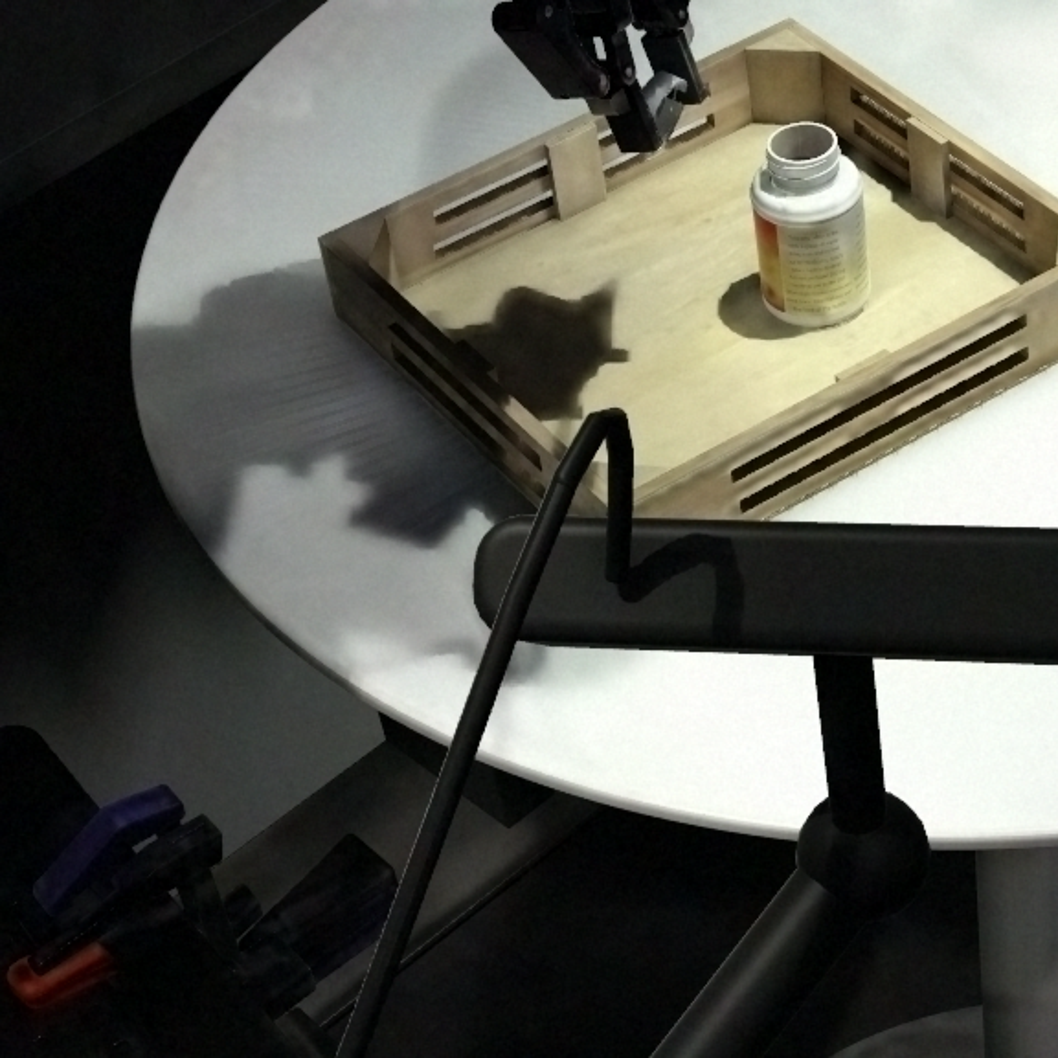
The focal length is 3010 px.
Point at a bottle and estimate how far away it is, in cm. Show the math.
Position in the image: (798, 241)
Endpoints: (801, 123), (817, 326)
Size in the image = sqrt((817 - 801)^2 + (326 - 123)^2) = 204 px
Physical size: about 10.2 cm
Distance = focal length * physical size / size in the image = 3010 * 10.2 / 204 = 150.5 cm
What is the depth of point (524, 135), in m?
1.675
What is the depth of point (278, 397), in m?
1.523
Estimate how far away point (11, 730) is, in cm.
141.9
